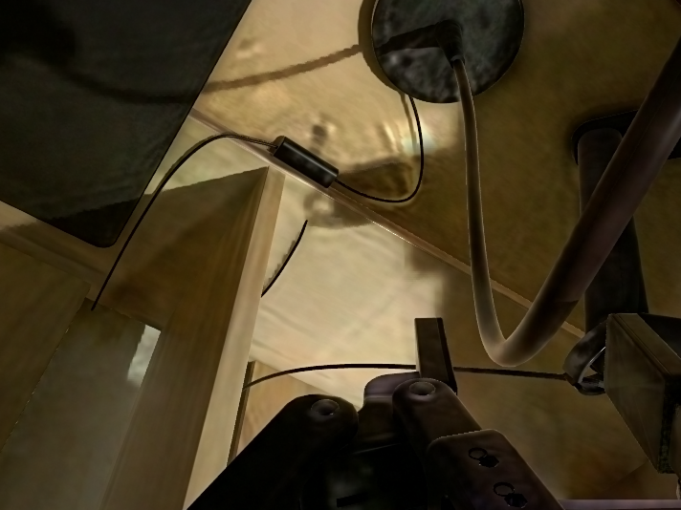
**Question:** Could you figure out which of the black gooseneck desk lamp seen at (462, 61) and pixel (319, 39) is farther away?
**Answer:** Pixel (319, 39)

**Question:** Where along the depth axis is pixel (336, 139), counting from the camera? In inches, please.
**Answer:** 23.1 in

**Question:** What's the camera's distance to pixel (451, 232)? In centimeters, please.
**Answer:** 64.0 cm

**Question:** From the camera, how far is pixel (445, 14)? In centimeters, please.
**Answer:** 49.8 cm

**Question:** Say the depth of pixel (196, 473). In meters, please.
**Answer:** 0.326 m

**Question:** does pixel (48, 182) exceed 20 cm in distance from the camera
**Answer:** Yes

